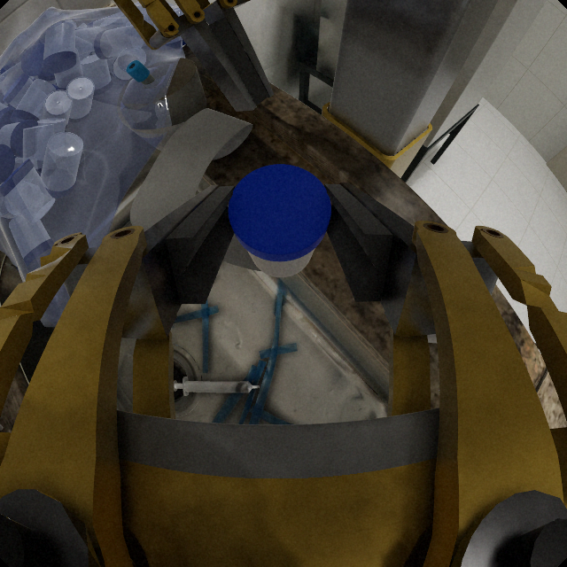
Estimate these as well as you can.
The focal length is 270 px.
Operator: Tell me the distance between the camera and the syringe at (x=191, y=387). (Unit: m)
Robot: Around 0.332 m
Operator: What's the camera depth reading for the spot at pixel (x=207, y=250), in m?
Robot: Around 0.087 m
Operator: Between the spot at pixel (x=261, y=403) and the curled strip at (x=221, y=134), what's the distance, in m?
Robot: Around 0.317 m
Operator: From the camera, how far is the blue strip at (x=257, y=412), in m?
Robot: Around 0.334 m
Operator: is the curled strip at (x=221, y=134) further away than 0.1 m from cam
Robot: Yep
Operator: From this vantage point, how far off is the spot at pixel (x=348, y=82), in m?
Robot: Around 0.315 m
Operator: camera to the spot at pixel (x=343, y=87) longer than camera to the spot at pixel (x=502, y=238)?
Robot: Yep
